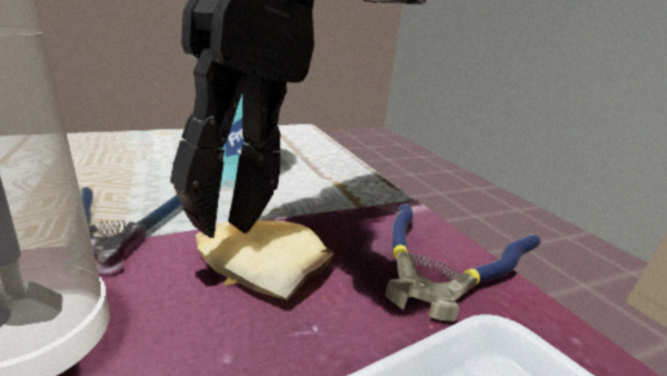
Q: Determine whether the yellow cloth at (241, 256) is positioned farther from the camera than point (130, 327).
A: Yes.
Q: Measure the straight-line distance from point (297, 74) to the blue handled pliers at (477, 275). Answer in a sentence.
A: The estimated distance from the blue handled pliers at (477, 275) to point (297, 74) is 236 mm.
Q: Who's farther from the camera here, point (256, 45) or the blue handled pliers at (477, 275)? Answer in a sentence.
A: Between point (256, 45) and the blue handled pliers at (477, 275), the greater distance from the camera belongs to the blue handled pliers at (477, 275).
Q: Out of point (261, 341) and point (142, 264), which one is the farther away? Answer in a sentence.
A: From the camera's viewpoint, the farther of point (261, 341) and point (142, 264) is point (142, 264).
